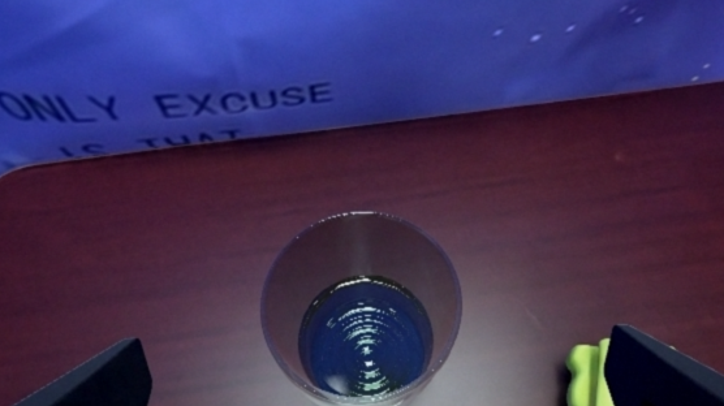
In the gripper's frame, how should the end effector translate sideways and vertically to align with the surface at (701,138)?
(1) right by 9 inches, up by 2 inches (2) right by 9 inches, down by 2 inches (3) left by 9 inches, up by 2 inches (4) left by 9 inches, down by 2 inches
2
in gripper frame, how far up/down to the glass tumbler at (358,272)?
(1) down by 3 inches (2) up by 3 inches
1
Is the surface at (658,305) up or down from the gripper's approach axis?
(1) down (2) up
1
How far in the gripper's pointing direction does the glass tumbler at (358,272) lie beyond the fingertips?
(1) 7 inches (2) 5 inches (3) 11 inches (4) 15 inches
2
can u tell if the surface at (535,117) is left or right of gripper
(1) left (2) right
2
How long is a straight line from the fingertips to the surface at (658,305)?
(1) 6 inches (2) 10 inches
2
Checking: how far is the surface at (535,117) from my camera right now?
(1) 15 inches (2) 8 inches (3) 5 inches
1
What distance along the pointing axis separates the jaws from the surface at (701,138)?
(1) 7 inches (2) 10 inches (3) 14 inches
2
